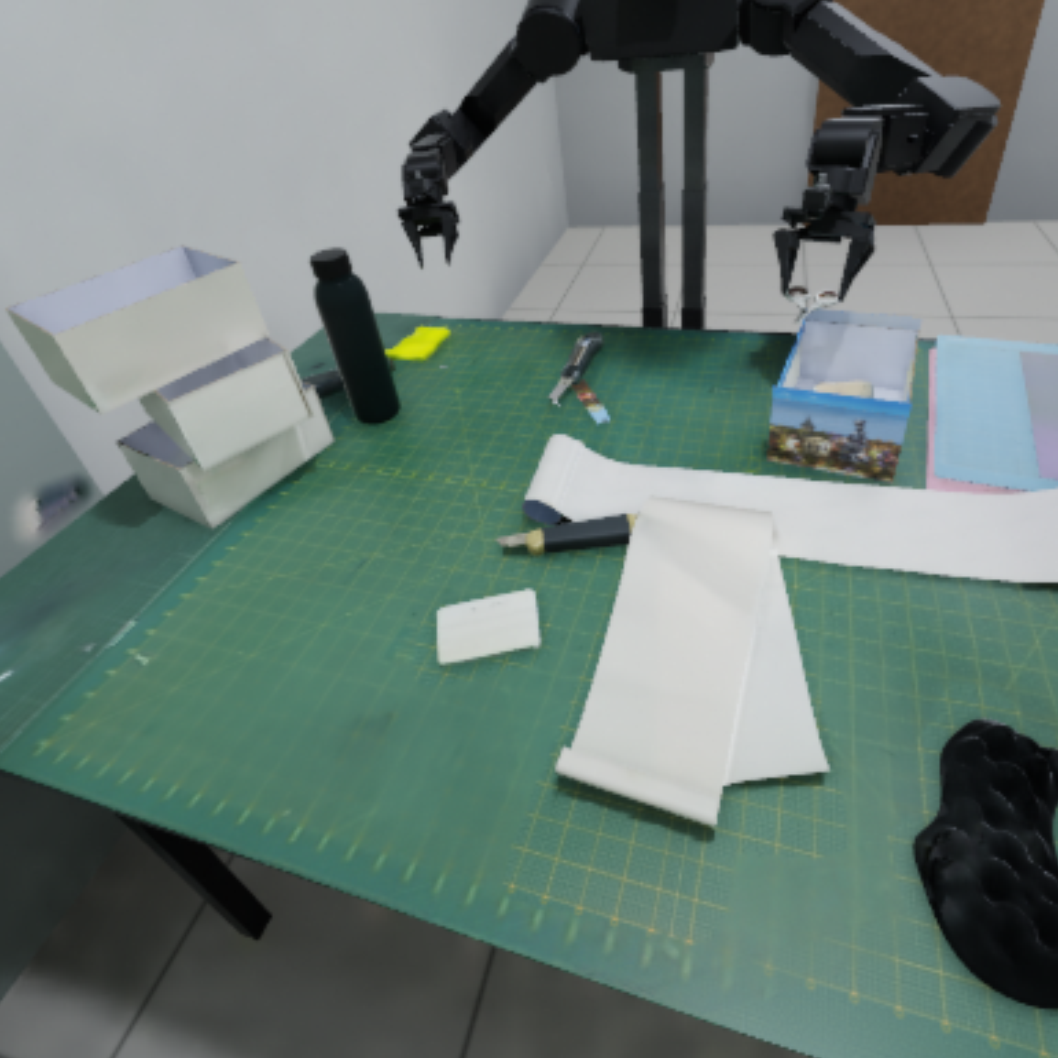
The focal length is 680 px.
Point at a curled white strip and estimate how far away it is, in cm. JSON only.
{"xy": [663, 636], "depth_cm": 64.0}
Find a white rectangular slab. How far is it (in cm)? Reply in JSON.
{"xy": [465, 622], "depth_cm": 67.6}
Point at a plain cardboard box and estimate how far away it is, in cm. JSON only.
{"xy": [105, 344], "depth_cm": 69.9}
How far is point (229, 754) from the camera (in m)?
0.592
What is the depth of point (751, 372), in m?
1.009
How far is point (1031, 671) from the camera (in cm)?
57.8
